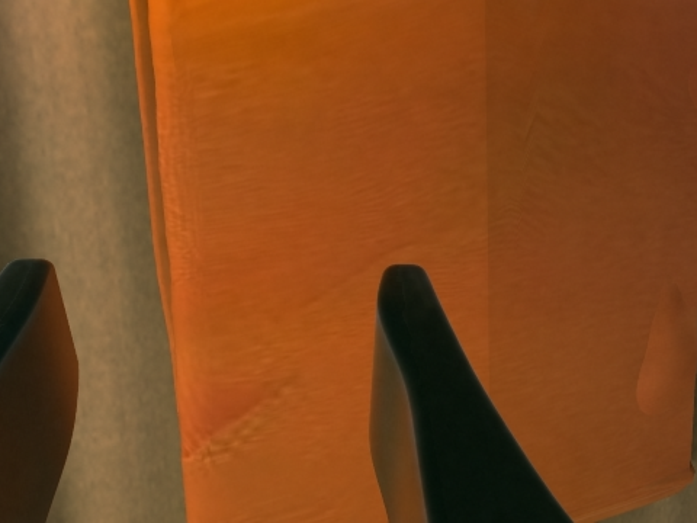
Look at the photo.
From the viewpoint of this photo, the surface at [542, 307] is 308 millimetres away.
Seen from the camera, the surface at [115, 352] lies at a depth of 286 millimetres.
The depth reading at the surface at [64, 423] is 132 millimetres.
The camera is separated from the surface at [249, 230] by 268 millimetres.
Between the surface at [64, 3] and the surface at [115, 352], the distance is 94 millimetres.
